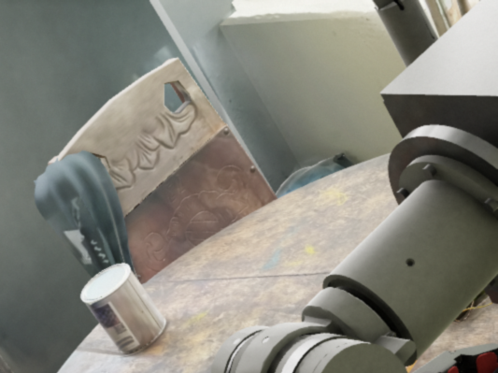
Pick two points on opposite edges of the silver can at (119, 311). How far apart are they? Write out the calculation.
Real size ≈ 9.8 cm
Edge pixels: (101, 325), (146, 293)
Size in the image = √((146 − 101)² + (325 − 293)²) = 55 px
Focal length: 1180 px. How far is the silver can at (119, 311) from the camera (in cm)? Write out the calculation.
Depth = focal length × real size / size in the image = 1180 × 9.8 / 55 = 210.3 cm
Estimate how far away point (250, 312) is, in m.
2.001
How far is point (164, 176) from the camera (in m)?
2.503
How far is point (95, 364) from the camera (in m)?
2.141
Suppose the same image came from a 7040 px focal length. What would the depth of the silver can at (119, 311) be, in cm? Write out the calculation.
Depth = focal length × real size / size in the image = 7040 × 9.8 / 55 = 1254.4 cm
